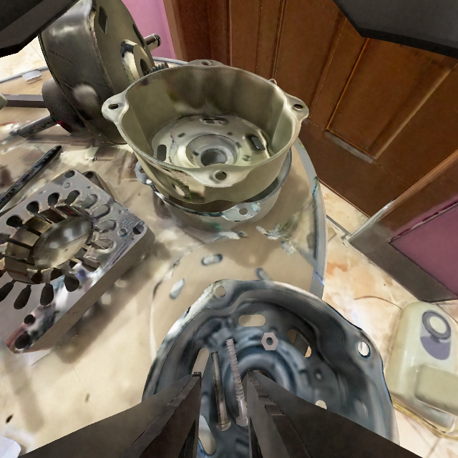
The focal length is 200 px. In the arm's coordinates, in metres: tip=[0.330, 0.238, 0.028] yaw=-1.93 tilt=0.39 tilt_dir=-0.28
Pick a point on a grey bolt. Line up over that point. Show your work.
Grey bolt: pixel (230, 344)
Where the gripper would land: (226, 377)
Offset right in the image ≈ 0.002 m
Offset up in the image ≈ 0.014 m
Image right, in the arm's axes = (cos(yaw), sin(yaw)) = (cos(-1.93), sin(-1.93)) = (-0.352, -0.936)
Image up, in the arm's axes = (-sin(yaw), cos(yaw)) = (0.936, -0.352)
Move = offset right × image right + offset up × image up = 0.002 × (-0.352, -0.936) + 0.014 × (0.936, -0.352) = (0.012, -0.007) m
Target = tip + move = (0.330, 0.238) + (0.012, -0.007) = (0.342, 0.231) m
Distance to move = √(0.012² + (-0.007)²) = 0.014 m
Lined up already (within 0.02 m)? 0.014 < 0.02, so yes
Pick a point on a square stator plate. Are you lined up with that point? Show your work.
Square stator plate: pixel (43, 305)
Where the gripper would land: (226, 377)
Offset right in the image ≈ -0.083 m
Offset up in the image ≈ 0.031 m
Image right, in the arm's axes = (cos(yaw), sin(yaw)) = (cos(-1.93), sin(-1.93)) = (-0.352, -0.936)
Image up, in the arm's axes = (-sin(yaw), cos(yaw)) = (0.936, -0.352)
Move = offset right × image right + offset up × image up = -0.083 × (-0.352, -0.936) + 0.031 × (0.936, -0.352) = (0.058, 0.067) m
Target = tip + move = (0.330, 0.238) + (0.058, 0.067) = (0.388, 0.305) m
Distance to move = √(0.058² + 0.067²) = 0.089 m
Lined up (within 0.02 m)? 0.089 ≥ 0.02, so no
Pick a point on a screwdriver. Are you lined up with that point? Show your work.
Screwdriver: pixel (42, 160)
Where the gripper would land: (226, 377)
Offset right in the image ≈ -0.144 m
Offset up in the image ≈ 0.138 m
Image right, in the arm's axes = (cos(yaw), sin(yaw)) = (cos(-1.93), sin(-1.93)) = (-0.352, -0.936)
Image up, in the arm's axes = (-sin(yaw), cos(yaw)) = (0.936, -0.352)
Move = offset right × image right + offset up × image up = -0.144 × (-0.352, -0.936) + 0.138 × (0.936, -0.352) = (0.180, 0.086) m
Target = tip + move = (0.330, 0.238) + (0.180, 0.086) = (0.510, 0.324) m
Distance to move = √(0.180² + 0.086²) = 0.199 m
Lined up (within 0.02 m)? 0.199 ≥ 0.02, so no
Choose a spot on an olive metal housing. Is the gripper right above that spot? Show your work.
Olive metal housing: pixel (167, 102)
Where the gripper would land: (226, 377)
Offset right in the image ≈ -0.036 m
Offset up in the image ≈ 0.149 m
Image right, in the arm's axes = (cos(yaw), sin(yaw)) = (cos(-1.93), sin(-1.93)) = (-0.352, -0.936)
Image up, in the arm's axes = (-sin(yaw), cos(yaw)) = (0.936, -0.352)
Move = offset right × image right + offset up × image up = -0.036 × (-0.352, -0.936) + 0.149 × (0.936, -0.352) = (0.152, -0.019) m
Target = tip + move = (0.330, 0.238) + (0.152, -0.019) = (0.482, 0.219) m
Distance to move = √(0.152² + (-0.019)²) = 0.153 m
Lined up (within 0.02 m)? 0.153 ≥ 0.02, so no
